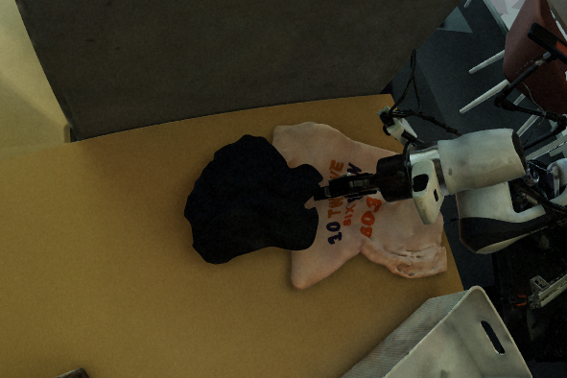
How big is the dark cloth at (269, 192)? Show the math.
Real size ≈ 23.6 cm
Edges: (185, 207), (319, 184)
Apparent size = √((319 - 185)² + (207 - 184)²) = 136 px
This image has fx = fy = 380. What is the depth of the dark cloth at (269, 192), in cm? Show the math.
Distance from the camera = focal length × real size / apparent size = 380 × 23.6 / 136 = 65.9 cm
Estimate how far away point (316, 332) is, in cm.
71.2
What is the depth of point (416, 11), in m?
0.635
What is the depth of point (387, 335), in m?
0.756
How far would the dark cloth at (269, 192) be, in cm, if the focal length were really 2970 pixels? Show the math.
Distance from the camera = focal length × real size / apparent size = 2970 × 23.6 / 136 = 515.4 cm
